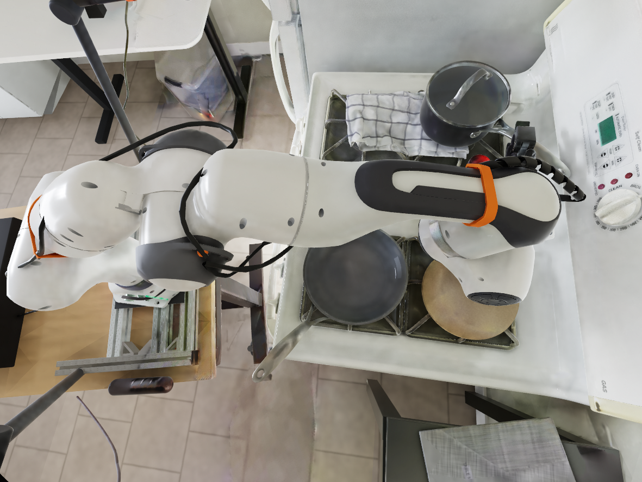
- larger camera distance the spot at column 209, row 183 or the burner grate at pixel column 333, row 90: the burner grate at pixel column 333, row 90
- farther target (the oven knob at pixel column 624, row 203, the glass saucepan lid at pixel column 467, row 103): the glass saucepan lid
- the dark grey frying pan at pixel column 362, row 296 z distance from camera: 609mm
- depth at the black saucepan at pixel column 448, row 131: 642mm
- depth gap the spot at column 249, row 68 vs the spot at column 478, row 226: 1697mm
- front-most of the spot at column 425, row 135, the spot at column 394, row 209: the spot at column 394, row 209
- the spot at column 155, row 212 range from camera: 342mm
